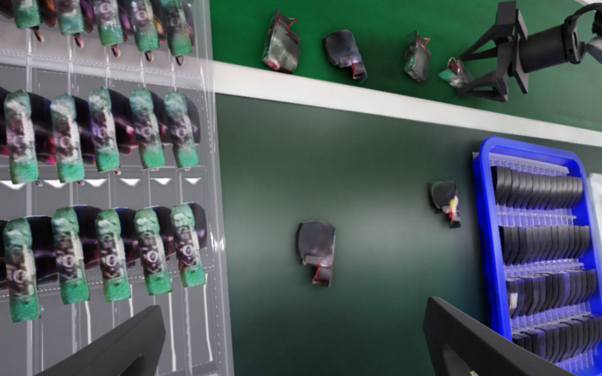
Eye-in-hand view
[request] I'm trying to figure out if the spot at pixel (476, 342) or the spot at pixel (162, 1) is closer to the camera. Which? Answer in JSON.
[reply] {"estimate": "spot at pixel (476, 342)"}
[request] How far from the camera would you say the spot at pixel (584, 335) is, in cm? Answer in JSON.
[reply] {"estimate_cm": 58.9}
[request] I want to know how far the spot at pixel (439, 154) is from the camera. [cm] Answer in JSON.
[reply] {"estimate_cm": 54.4}
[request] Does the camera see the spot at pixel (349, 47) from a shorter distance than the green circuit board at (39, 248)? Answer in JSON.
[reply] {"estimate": false}
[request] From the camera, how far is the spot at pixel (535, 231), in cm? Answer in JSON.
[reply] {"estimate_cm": 56.4}
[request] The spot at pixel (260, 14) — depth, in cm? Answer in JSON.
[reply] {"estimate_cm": 42.8}
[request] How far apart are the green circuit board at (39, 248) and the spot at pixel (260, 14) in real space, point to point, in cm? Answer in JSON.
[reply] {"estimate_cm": 36.3}
